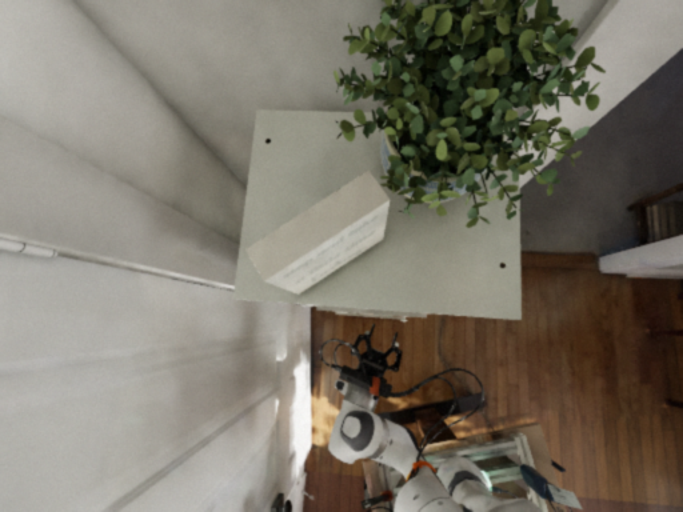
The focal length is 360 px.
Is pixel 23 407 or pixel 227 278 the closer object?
pixel 23 407

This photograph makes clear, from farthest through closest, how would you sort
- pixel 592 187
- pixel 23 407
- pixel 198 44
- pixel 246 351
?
pixel 592 187 > pixel 246 351 > pixel 198 44 > pixel 23 407

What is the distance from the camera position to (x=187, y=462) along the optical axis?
0.672 metres

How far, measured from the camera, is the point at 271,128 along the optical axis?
565 millimetres

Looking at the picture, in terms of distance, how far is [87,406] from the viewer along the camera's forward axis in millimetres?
449

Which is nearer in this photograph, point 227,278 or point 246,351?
point 227,278

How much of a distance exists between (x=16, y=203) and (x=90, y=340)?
0.636 ft

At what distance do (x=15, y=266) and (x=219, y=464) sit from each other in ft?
2.125

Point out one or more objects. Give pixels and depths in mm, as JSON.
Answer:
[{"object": "white box sign", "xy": [360, 219], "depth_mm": 351}, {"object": "potted plant", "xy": [426, 126], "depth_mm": 353}]

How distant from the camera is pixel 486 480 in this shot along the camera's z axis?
107.4 cm

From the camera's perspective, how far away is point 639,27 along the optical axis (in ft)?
1.297

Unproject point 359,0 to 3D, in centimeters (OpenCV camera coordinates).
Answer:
(2.0, -28.4, 39.6)

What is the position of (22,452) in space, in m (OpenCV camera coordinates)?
(-0.326, 0.201, 0.364)

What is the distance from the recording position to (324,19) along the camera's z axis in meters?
0.423

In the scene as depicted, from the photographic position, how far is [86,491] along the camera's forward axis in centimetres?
44.2

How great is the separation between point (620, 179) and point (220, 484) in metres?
2.529

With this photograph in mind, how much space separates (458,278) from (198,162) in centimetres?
55.3

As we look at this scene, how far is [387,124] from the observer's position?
1.311 feet
